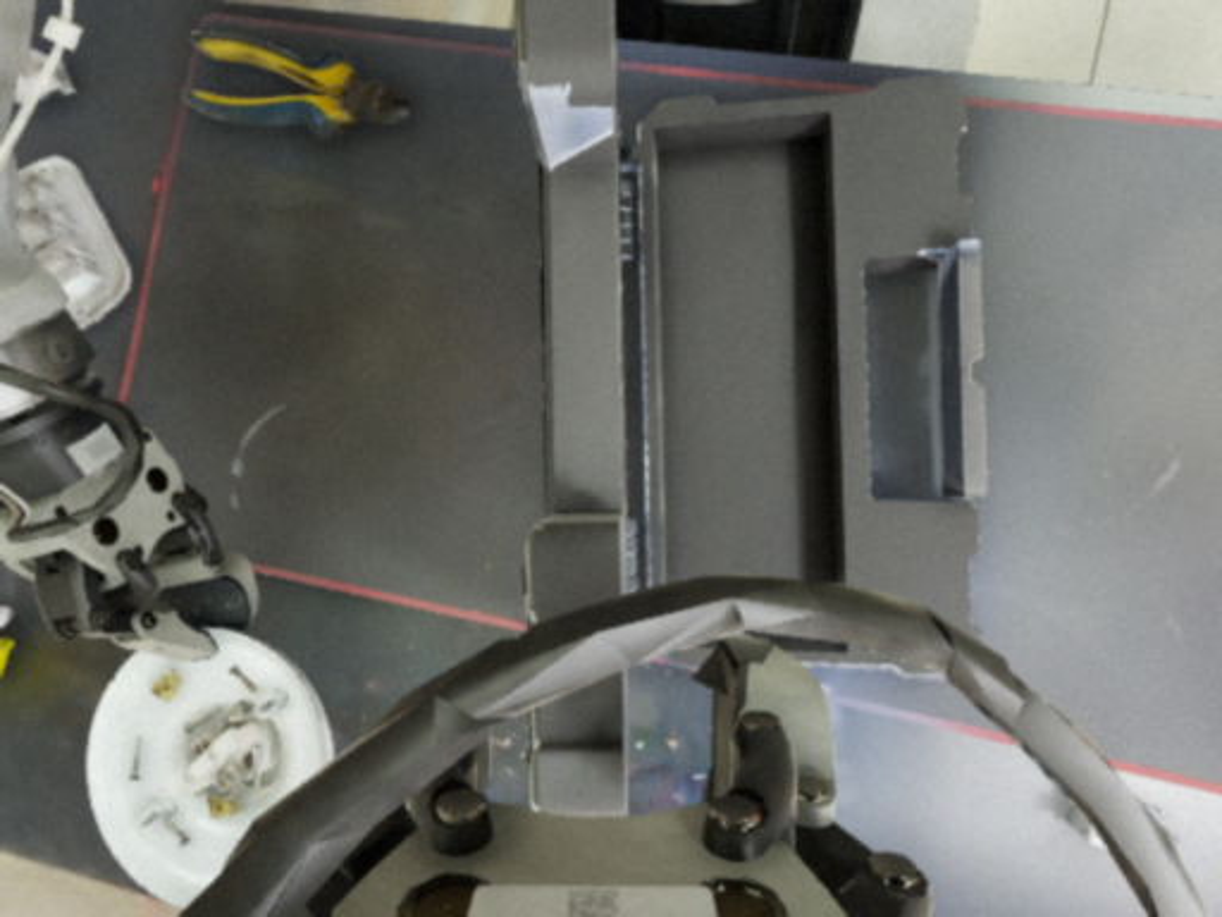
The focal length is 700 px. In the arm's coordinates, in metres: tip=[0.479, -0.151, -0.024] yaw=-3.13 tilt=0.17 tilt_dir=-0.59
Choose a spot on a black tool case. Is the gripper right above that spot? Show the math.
Black tool case: pixel (779, 266)
Going straight down, the gripper lands at: (602, 700)
Offset right in the picture ≈ 0.072 m
Offset up in the picture ≈ 0.189 m
Picture right, in the arm's axes = (cos(yaw), sin(yaw)) = (cos(-3.13), sin(-3.13)) = (-1.000, -0.012)
Picture up, in the arm's axes = (-sin(yaw), cos(yaw)) = (0.012, -1.000)
Move = offset right * picture right + offset up * picture up = 0.072 * (-1.000, -0.012) + 0.189 * (0.012, -1.000) = (-0.070, -0.190) m
New position = tip + move = (0.479, -0.151) + (-0.070, -0.190) = (0.409, -0.341) m
Distance to move = sqrt((-0.070)^2 + (-0.190)^2) = 0.202 m
Lined up (within 0.02 m)? 0.202 >= 0.02, so no
